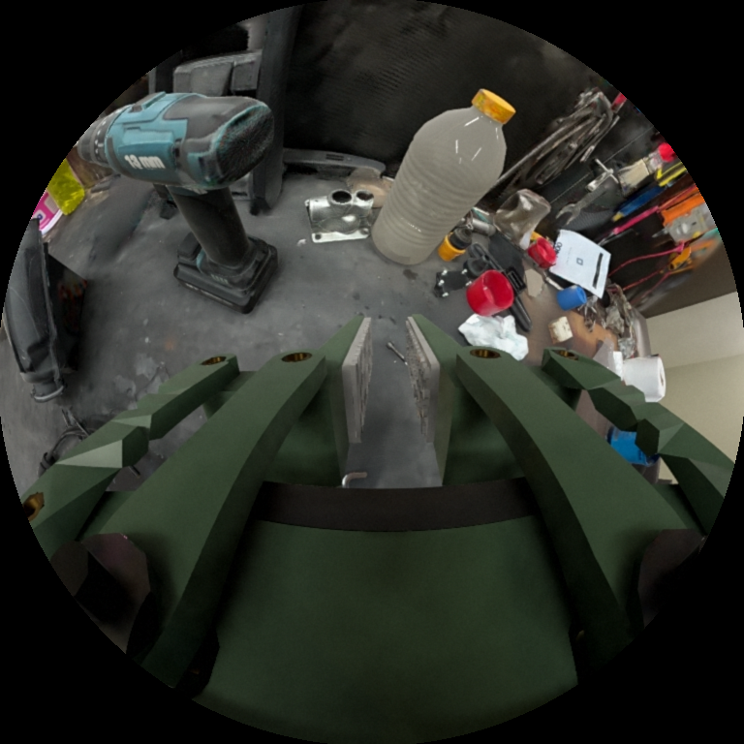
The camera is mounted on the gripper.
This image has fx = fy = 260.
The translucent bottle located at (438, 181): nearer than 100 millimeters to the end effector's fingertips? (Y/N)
N
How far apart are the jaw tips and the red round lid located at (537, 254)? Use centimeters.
40.1 centimeters
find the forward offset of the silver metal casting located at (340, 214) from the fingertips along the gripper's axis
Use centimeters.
18.3 centimeters
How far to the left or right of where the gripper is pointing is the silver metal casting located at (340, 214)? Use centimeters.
5.3 centimeters to the left
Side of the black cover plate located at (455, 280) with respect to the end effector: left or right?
right
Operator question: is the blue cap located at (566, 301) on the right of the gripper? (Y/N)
Y
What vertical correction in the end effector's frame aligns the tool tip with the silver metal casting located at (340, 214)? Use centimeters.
10.4 centimeters up
